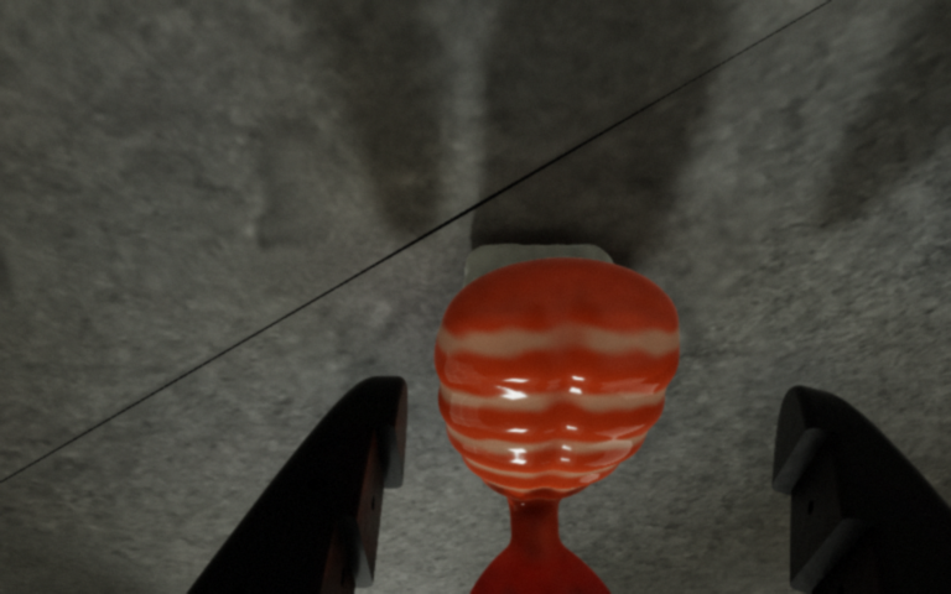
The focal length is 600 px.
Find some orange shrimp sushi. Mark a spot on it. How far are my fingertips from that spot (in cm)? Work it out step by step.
Where the fingertips would meet: at (545, 383), depth ≈ 6.9 cm
Orange shrimp sushi: at (575, 392), depth ≈ 5.2 cm
Forward = object depth − fingertip depth = 5.2 − 6.9 = -1.7 cm
Right of the fingertips ≈ 0.1 cm
Down from the fingertips ≈ -0.2 cm
Total distance = √(forward² + right² + down²) = √((-1.7)² + 0.1² + (-0.2)²) = 1.7 cm
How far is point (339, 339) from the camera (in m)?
0.08
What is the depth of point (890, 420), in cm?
9.6
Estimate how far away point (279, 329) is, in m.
0.08
